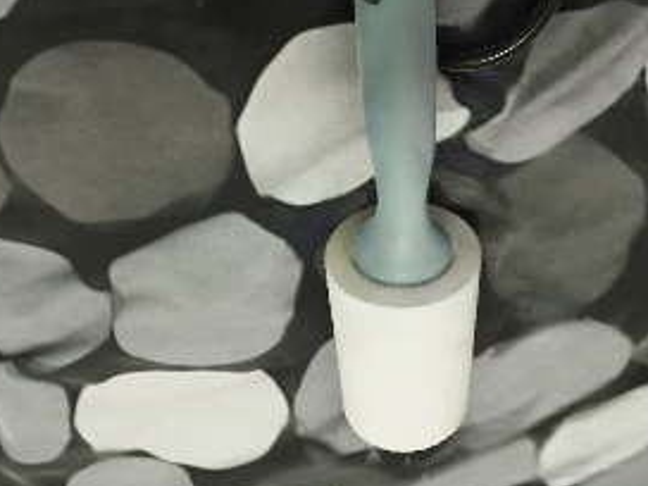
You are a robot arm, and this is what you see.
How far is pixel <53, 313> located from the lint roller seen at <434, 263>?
17.4 centimetres

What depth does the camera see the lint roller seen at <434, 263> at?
26.8 centimetres

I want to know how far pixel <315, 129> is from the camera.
26.8 centimetres

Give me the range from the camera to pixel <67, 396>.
37.3 centimetres

